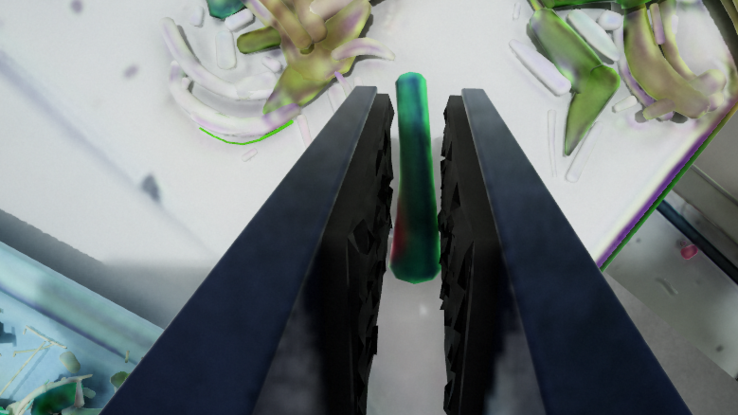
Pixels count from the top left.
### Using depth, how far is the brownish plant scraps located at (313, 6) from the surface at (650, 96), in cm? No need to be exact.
around 9 cm

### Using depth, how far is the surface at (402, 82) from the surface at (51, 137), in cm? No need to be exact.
around 11 cm

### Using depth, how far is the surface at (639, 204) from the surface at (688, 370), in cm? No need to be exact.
around 51 cm

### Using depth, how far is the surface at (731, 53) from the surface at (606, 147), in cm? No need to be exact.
around 4 cm

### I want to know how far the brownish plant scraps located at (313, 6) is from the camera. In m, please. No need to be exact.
around 0.14 m

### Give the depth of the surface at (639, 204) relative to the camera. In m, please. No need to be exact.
around 0.13 m

